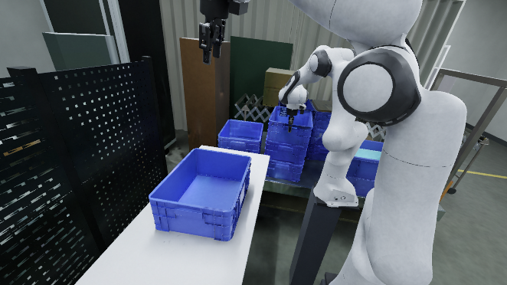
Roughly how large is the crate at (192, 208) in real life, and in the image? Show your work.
Actual span ≈ 36.8 cm
Edges: (158, 185), (244, 200)
Span in pixels = √((244 − 158)² + (200 − 185)²) = 87 px
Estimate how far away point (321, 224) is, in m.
1.072
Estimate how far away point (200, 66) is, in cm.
195.1
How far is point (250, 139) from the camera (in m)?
1.910
